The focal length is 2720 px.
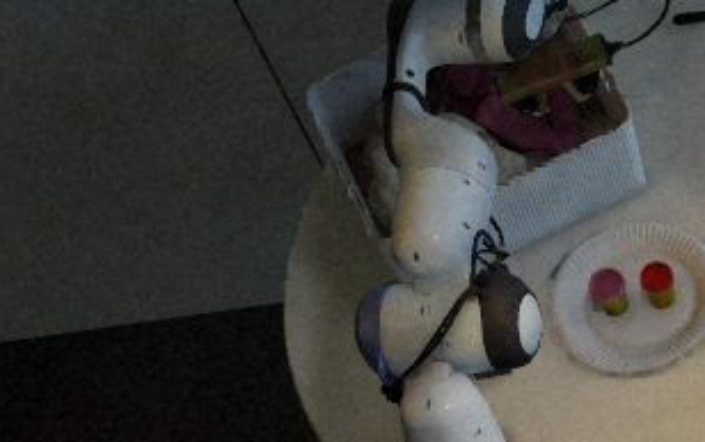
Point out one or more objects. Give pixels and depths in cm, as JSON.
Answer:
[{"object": "black plastic table knife", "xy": [696, 17], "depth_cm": 379.2}]

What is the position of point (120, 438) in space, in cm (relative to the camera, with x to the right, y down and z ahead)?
(-42.8, 40.0, 500.3)

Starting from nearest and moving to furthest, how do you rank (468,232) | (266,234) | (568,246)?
1. (468,232)
2. (568,246)
3. (266,234)

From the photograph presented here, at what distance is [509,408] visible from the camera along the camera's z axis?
11.635 feet

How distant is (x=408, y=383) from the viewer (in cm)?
307.8

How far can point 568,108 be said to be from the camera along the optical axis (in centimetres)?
368.5

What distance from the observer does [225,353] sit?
16.525 feet

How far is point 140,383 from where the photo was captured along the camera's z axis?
505.4 centimetres

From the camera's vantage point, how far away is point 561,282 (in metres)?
3.599

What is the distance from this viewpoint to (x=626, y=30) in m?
3.818

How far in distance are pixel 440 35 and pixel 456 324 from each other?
38.7 centimetres

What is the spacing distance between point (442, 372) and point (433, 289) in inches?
3.68

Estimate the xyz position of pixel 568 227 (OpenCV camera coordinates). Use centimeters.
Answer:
(29.2, 0.9, 367.0)

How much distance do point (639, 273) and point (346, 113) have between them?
481 mm

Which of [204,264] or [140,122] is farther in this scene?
[204,264]

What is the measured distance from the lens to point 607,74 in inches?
141.71

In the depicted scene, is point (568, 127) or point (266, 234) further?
point (266, 234)

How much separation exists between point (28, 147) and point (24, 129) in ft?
0.181
